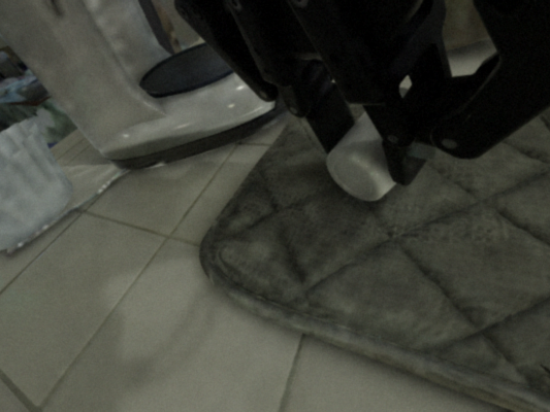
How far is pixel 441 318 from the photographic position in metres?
0.11

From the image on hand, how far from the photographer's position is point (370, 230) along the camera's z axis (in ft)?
0.48

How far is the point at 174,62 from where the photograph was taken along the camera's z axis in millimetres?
294

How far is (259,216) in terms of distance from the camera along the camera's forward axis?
0.555ft

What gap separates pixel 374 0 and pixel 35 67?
0.811ft

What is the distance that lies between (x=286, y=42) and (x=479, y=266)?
12.2cm

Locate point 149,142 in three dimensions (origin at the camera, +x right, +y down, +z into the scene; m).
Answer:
(-0.114, -0.057, 0.229)

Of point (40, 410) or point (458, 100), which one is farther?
point (40, 410)

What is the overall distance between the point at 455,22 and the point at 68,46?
1.029 ft

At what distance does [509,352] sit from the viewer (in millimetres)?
101

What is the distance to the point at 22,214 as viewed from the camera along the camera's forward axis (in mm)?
204

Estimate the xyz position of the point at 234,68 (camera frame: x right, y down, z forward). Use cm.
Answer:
(-2.0, -6.7, 12.6)

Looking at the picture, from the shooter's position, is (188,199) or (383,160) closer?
(383,160)

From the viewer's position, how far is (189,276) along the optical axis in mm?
159

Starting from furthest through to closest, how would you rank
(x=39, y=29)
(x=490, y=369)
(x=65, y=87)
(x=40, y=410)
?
(x=65, y=87) > (x=39, y=29) > (x=40, y=410) > (x=490, y=369)

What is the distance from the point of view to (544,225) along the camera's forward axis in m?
0.13

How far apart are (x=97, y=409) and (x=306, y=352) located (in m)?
0.10
